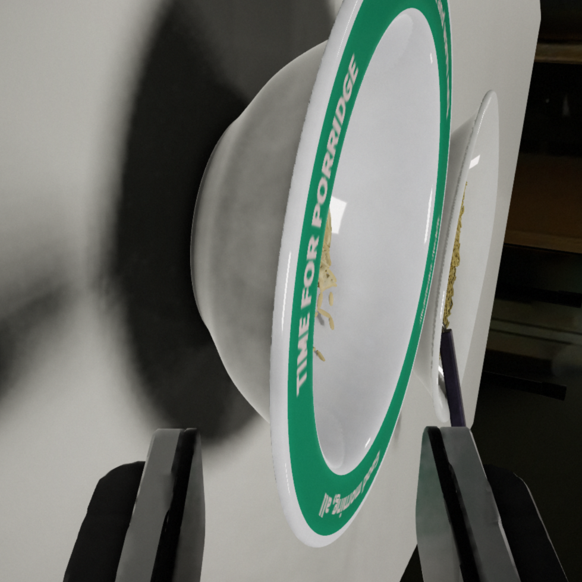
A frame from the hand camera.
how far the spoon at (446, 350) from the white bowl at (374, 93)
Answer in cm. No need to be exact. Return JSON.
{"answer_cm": 30}
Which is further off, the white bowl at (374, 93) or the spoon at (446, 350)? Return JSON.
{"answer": "spoon"}
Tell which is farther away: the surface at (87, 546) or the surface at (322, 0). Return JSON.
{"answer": "surface at (322, 0)"}
